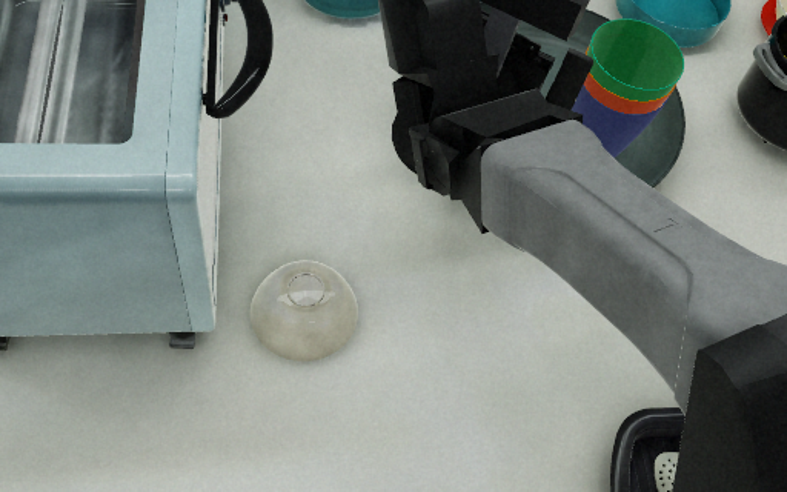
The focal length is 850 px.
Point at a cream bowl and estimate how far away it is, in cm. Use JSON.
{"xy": [312, 297], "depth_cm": 62.3}
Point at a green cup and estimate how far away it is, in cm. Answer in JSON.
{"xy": [646, 59], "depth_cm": 72.3}
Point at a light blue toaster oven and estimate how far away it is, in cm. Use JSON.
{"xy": [139, 274], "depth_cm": 53.3}
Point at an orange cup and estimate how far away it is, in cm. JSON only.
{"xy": [621, 102], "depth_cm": 67.7}
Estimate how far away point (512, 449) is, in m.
0.617
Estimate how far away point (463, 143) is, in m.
0.476
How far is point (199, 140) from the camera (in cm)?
49.0
